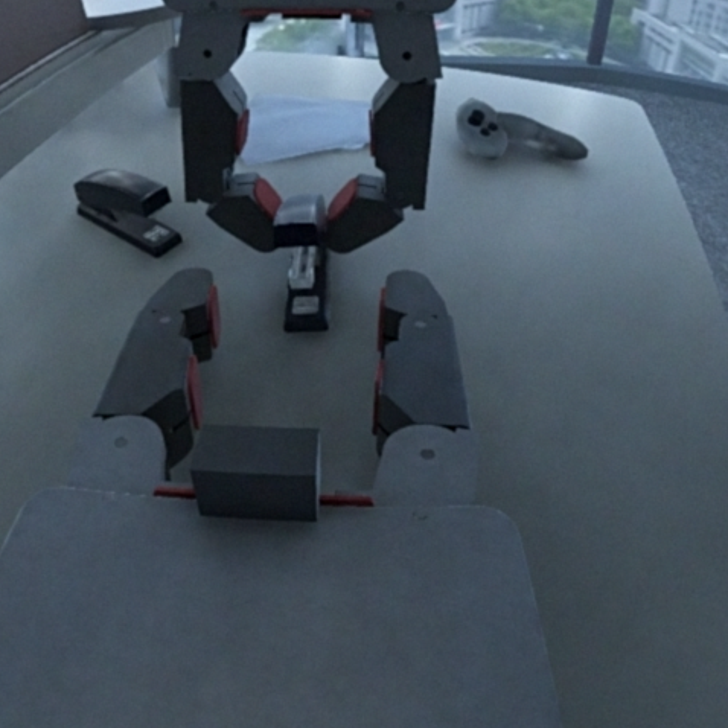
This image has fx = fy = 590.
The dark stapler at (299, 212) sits 0.365 meters from the camera.
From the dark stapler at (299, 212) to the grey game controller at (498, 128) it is 0.317 meters.
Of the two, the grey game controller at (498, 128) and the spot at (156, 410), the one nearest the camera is the spot at (156, 410).
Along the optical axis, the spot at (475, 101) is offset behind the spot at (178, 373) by 0.332 meters.
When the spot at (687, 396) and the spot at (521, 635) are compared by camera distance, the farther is the spot at (687, 396).
